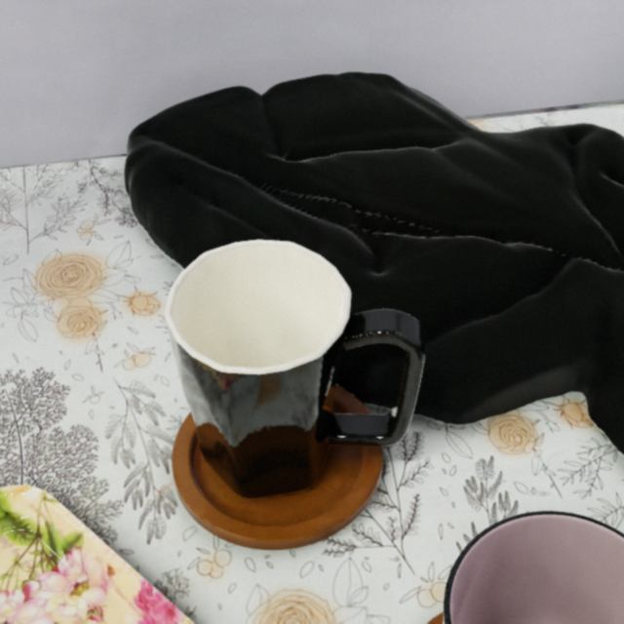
1. How far should the jaws open to grab the mug seen at <237, 305> (mm)? Digits only.
114
2. What's the z-distance of the mug seen at <237, 305> from the camera (mm)? Digits only.
518
